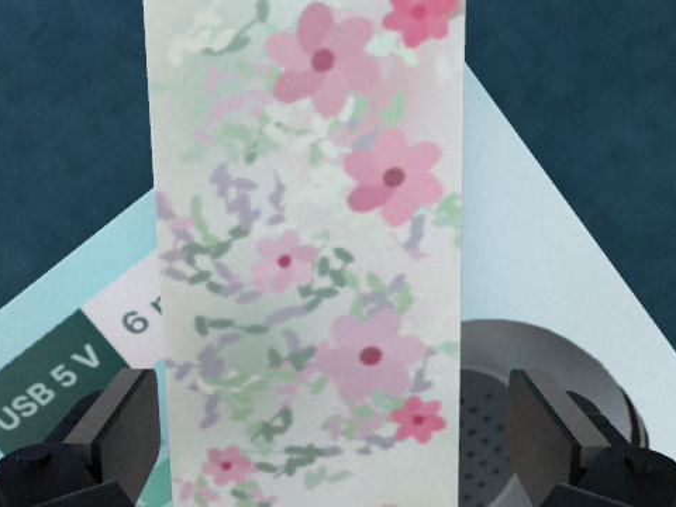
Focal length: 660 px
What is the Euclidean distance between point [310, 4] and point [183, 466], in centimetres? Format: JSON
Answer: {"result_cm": 9.7}
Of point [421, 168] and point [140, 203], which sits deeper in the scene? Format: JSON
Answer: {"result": "point [140, 203]"}
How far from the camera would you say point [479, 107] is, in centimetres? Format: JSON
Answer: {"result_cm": 15.7}
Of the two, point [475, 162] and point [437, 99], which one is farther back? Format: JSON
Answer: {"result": "point [475, 162]"}
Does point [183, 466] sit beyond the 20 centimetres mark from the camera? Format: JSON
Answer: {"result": false}
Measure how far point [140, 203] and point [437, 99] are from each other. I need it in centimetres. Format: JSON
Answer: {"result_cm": 7.9}
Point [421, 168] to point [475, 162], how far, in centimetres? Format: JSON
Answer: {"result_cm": 3.7}
